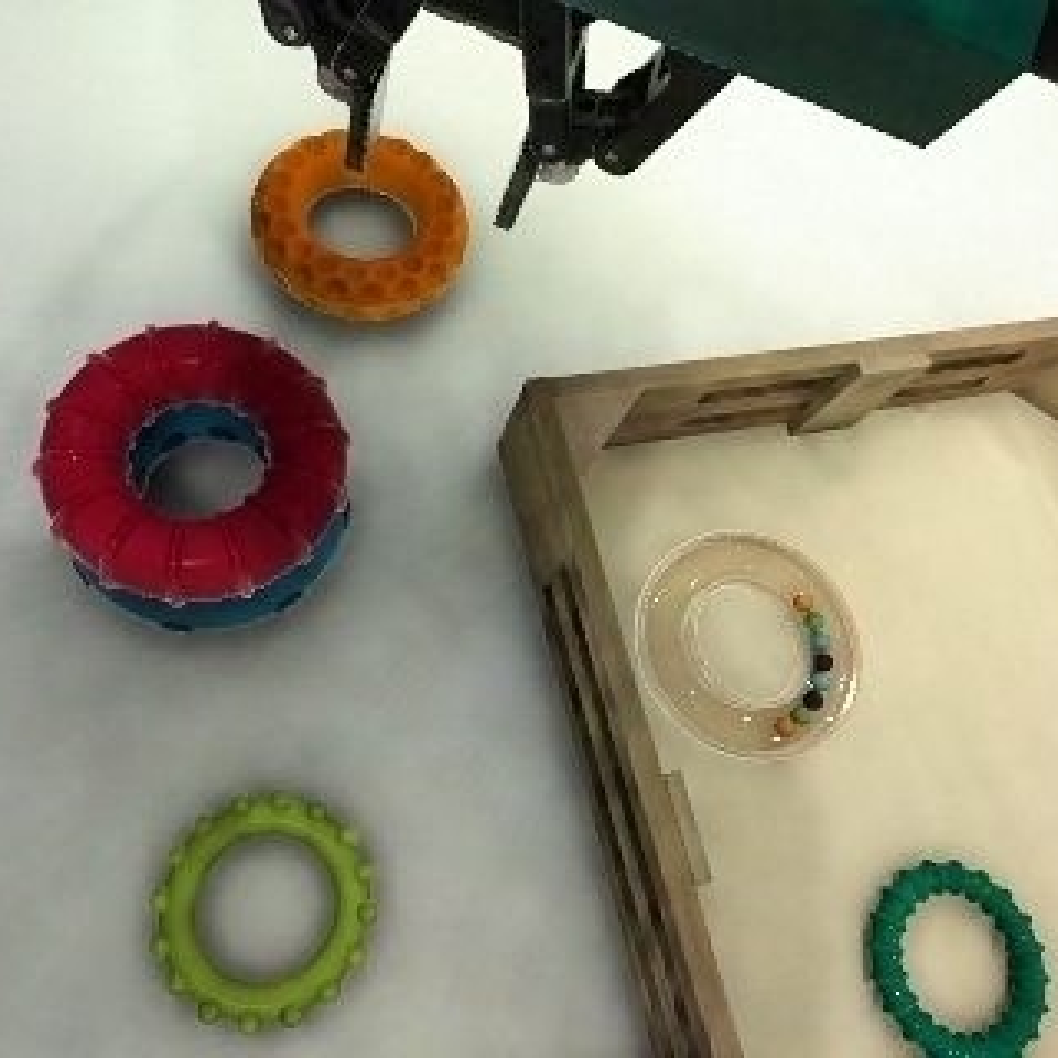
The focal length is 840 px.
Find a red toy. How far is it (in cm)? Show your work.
Location: (173, 375)
Endpoints: (46, 422), (345, 505)
Span in pixels = sqrt((345 - 46)**2 + (505 - 422)**2) = 310 px
Actual span ~ 9.2 cm
Distance = focal length * actual span / span in pixels = 840 * 9.2 / 310 = 24.9 cm
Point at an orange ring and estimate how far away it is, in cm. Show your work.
Location: (421, 180)
Endpoints: (252, 224), (469, 224)
Span in pixels = 469 - 252 = 217 px
Actual span ~ 8.7 cm
Distance = focal length * actual span / span in pixels = 840 * 8.7 / 217 = 33.7 cm
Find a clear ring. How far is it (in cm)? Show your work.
Location: (828, 695)
Endpoints: (661, 559), (832, 730)
Span in pixels = sqrt((832 - 661)**2 + (730 - 559)**2) = 242 px
Actual span ~ 8.2 cm
Distance = focal length * actual span / span in pixels = 840 * 8.2 / 242 = 28.5 cm
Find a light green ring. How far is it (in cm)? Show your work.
Location: (256, 1010)
Endpoints: (159, 912), (376, 912)
Span in pixels = 376 - 159 = 217 px
Actual span ~ 6.4 cm
Distance = focal length * actual span / span in pixels = 840 * 6.4 / 217 = 24.8 cm
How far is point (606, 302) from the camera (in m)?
0.366
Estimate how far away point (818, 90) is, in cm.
12.3
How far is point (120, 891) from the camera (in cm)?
25.9
